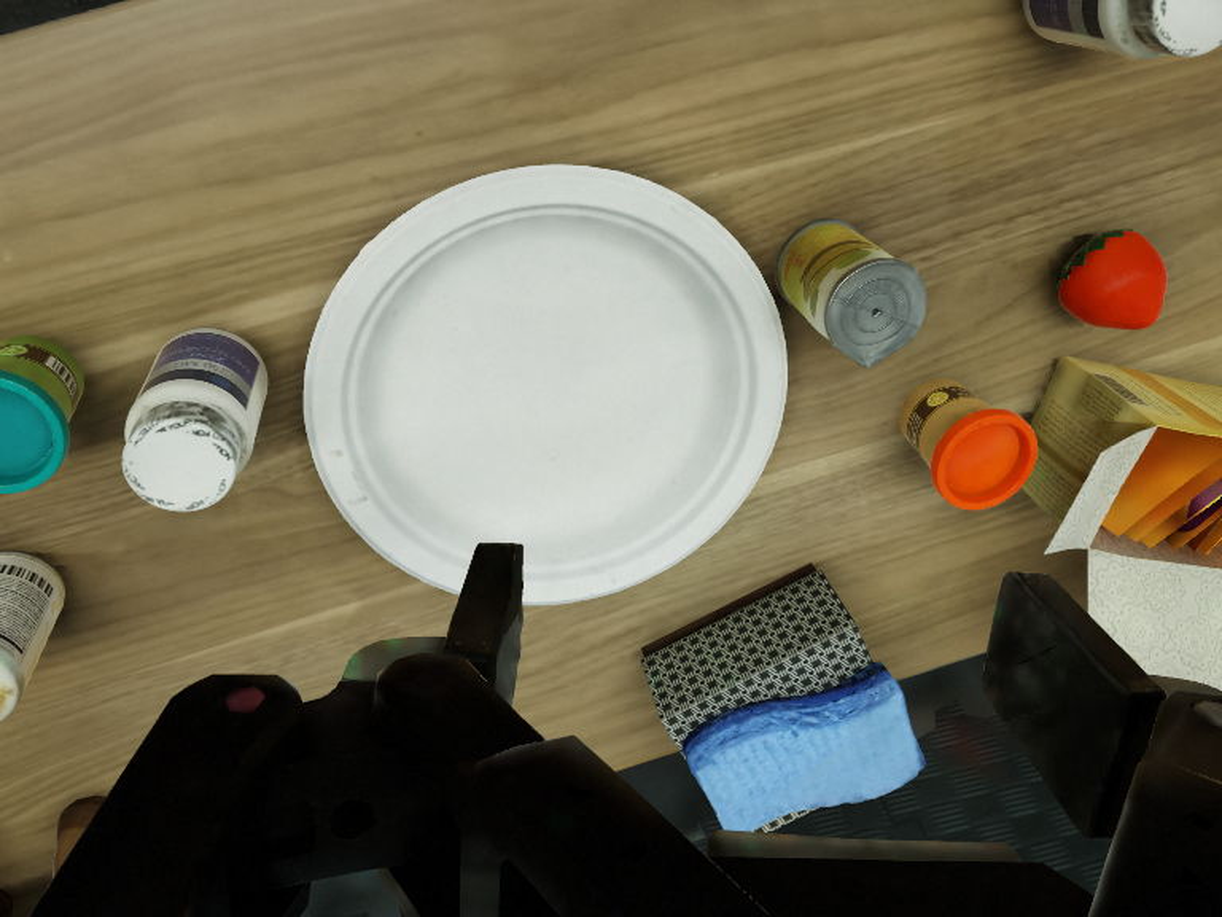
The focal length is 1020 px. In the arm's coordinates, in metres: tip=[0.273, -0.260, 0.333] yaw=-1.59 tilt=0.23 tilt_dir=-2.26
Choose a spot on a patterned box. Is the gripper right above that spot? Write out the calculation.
Patterned box: at (815, 653)
Spot straight below the gripper: (537, 182)
Offset right in the picture ≈ 0.140 m
Offset up in the picture ≈ -0.221 m
Picture right, in the arm's axes = (cos(yaw), sin(yaw)) = (cos(-1.59), sin(-1.59)) = (-0.019, -1.000)
Picture up, in the arm's axes = (-sin(yaw), cos(yaw)) = (1.000, -0.019)
Move = offset right * picture right + offset up * picture up = 0.140 * (-0.019, -1.000) + (-0.221) * (1.000, -0.019) = (-0.224, -0.136) m
Goal = tip + move = (0.273, -0.260) + (-0.224, -0.136) = (0.049, -0.396) m
Length of the move = sqrt((-0.224)^2 + (-0.136)^2) = 0.262 m
Lined up (within 0.02 m)? 0.262 >= 0.02, so no
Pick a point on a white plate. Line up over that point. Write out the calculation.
White plate: at (613, 344)
Spot straight below the gripper: (537, 182)
Offset right in the picture ≈ 0.040 m
Offset up in the picture ≈ -0.078 m
Picture right, in the arm's axes = (cos(yaw), sin(yaw)) = (cos(-1.59), sin(-1.59)) = (-0.019, -1.000)
Picture up, in the arm's axes = (-sin(yaw), cos(yaw)) = (1.000, -0.019)
Move = offset right * picture right + offset up * picture up = 0.040 * (-0.019, -1.000) + (-0.078) * (1.000, -0.019) = (-0.079, -0.039) m
Goal = tip + move = (0.273, -0.260) + (-0.079, -0.039) = (0.194, -0.299) m
Length of the move = sqrt((-0.079)^2 + (-0.039)^2) = 0.088 m
Lined up to begin with (within 0.02 m)? 0.088 >= 0.02, so no
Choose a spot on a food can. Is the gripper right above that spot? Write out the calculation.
Food can: at (855, 279)
Spot straight below the gripper: (537, 182)
Offset right in the picture ≈ 0.124 m
Offset up in the picture ≈ -0.027 m
Picture right, in the arm's axes = (cos(yaw), sin(yaw)) = (cos(-1.59), sin(-1.59)) = (-0.019, -1.000)
Picture up, in the arm's axes = (-sin(yaw), cos(yaw)) = (1.000, -0.019)
Move = offset right * picture right + offset up * picture up = 0.124 * (-0.019, -1.000) + (-0.027) * (1.000, -0.019) = (-0.029, -0.123) m
Goal = tip + move = (0.273, -0.260) + (-0.029, -0.123) = (0.244, -0.383) m
Length of the move = sqrt((-0.029)^2 + (-0.123)^2) = 0.126 m
Lined up (within 0.02 m)? 0.126 >= 0.02, so no
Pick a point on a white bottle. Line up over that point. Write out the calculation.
White bottle: at (182, 376)
Spot straight below the gripper: (537, 182)
Offset right in the picture ≈ -0.138 m
Offset up in the picture ≈ -0.069 m
Picture right, in the arm's axes = (cos(yaw), sin(yaw)) = (cos(-1.59), sin(-1.59)) = (-0.019, -1.000)
Picture up, in the arm's axes = (-sin(yaw), cos(yaw)) = (1.000, -0.019)
Move = offset right * picture right + offset up * picture up = -0.138 * (-0.019, -1.000) + (-0.069) * (1.000, -0.019) = (-0.066, 0.139) m
Goal = tip + move = (0.273, -0.260) + (-0.066, 0.139) = (0.207, -0.121) m
Length of the move = sqrt((-0.066)^2 + 0.139^2) = 0.154 m
Lined up to begin with (within 0.02 m)? 0.154 >= 0.02, so no
